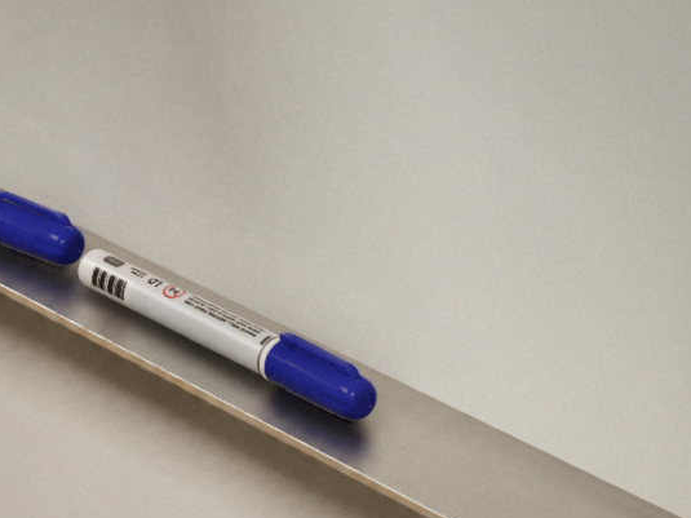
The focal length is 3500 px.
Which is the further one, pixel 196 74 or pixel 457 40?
pixel 196 74

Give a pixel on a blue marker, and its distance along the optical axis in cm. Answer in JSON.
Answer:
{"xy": [233, 331], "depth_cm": 119.4}

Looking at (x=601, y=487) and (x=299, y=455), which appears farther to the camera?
(x=299, y=455)

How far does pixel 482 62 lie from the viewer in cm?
111.7

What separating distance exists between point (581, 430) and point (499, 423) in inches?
1.45

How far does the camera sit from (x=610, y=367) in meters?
1.112

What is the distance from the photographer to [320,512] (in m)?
1.279

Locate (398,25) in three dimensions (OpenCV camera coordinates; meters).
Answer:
(0.017, -0.076, 1.140)

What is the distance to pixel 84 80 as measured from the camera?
1.263m

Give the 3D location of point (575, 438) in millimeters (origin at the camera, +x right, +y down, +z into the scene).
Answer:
(74, 58, 1131)

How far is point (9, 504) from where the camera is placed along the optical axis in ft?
4.650

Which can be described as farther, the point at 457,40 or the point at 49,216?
the point at 49,216

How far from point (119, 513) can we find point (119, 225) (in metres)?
0.147

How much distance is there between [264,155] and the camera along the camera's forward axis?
3.950ft

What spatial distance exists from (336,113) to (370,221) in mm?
38

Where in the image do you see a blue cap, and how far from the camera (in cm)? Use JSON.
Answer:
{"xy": [336, 379], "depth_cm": 116.1}

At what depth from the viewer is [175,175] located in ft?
4.071

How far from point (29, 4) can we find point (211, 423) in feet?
0.562

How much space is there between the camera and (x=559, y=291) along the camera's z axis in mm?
1119
